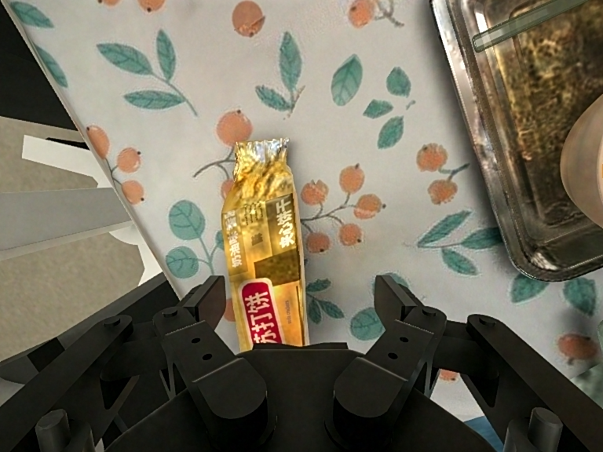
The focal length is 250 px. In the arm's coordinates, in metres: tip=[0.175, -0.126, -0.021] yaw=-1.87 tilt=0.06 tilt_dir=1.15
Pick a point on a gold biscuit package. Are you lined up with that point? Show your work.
Gold biscuit package: at (262, 284)
Spot straight below the gripper: (305, 250)
Gap right in the image ~ -0.030 m
Gap up in the image ~ -0.015 m
Image right, in the arm's axes = (cos(yaw), sin(yaw)) = (cos(-1.87), sin(-1.87)) = (-0.295, -0.956)
Image up, in the arm's axes = (-sin(yaw), cos(yaw)) = (0.956, -0.295)
Move = gap right * image right + gap up * image up = -0.030 * (-0.295, -0.956) + (-0.015) * (0.956, -0.295) = (-0.005, 0.033) m
Goal = tip + move = (0.175, -0.126) + (-0.005, 0.033) = (0.170, -0.093) m
Length of the move = sqrt((-0.005)**2 + 0.033**2) = 0.033 m
Lined up (within 0.02 m)? 0.033 >= 0.02, so no
